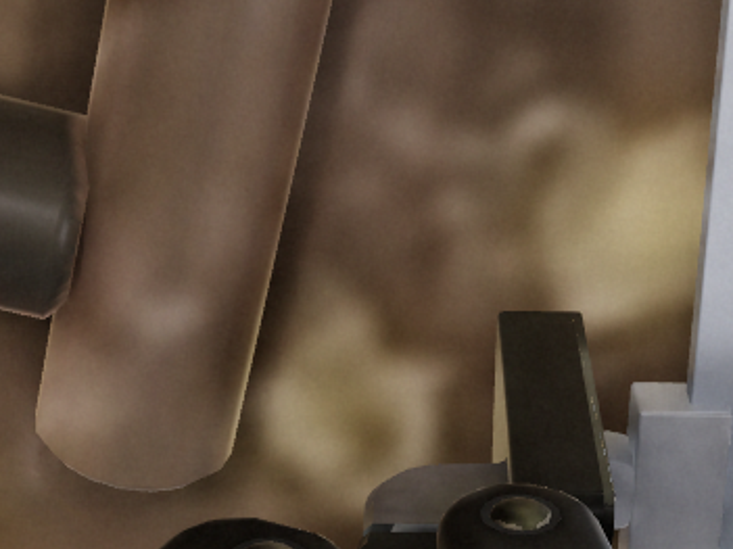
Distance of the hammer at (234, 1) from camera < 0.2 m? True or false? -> True
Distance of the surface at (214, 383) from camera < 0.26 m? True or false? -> True
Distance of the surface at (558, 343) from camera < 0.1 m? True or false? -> False
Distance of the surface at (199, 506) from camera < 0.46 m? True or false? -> True
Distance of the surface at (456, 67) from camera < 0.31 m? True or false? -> True
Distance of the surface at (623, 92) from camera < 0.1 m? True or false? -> False
